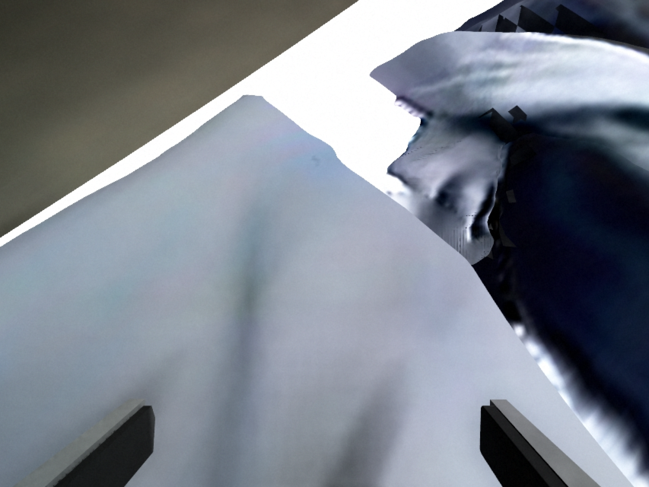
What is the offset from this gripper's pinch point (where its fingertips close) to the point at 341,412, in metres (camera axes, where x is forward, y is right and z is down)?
(0.033, 0.009, 0.017)

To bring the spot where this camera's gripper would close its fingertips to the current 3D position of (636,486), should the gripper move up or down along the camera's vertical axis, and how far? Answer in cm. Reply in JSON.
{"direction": "down", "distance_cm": 4.5}

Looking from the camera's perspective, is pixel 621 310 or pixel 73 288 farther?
pixel 73 288

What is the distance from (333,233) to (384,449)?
97 millimetres

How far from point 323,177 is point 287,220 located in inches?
1.51

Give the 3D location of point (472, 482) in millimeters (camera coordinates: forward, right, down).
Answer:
(90, 51, 82)

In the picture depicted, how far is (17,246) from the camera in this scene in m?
0.174

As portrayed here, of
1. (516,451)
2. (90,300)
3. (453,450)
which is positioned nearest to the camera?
(516,451)

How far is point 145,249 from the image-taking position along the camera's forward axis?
6.73 inches

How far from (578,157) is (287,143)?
0.205m

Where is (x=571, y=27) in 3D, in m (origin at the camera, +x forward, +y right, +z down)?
(0.260, 0.253, -0.221)

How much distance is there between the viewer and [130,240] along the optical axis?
176 mm

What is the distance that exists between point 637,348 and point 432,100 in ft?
0.944

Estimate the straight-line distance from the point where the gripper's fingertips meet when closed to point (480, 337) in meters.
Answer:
0.080

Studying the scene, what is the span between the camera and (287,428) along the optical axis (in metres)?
0.098

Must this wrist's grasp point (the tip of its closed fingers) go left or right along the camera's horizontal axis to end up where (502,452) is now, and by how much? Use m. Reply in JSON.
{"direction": "right", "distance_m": 0.040}

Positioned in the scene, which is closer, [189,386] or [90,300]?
[189,386]

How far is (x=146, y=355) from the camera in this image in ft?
0.444

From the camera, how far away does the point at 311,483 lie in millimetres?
89

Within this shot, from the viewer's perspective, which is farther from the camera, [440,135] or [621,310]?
[440,135]

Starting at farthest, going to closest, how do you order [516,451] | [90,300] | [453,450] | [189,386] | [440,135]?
[440,135], [90,300], [189,386], [453,450], [516,451]

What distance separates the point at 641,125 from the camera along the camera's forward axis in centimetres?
15.3

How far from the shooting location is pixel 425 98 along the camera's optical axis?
1.008ft

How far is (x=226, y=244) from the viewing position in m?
0.167

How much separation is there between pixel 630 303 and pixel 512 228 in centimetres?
6.8

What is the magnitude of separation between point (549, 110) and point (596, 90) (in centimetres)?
2.6

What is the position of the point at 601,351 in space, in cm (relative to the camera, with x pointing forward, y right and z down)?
(12.0, 13.2, 5.1)
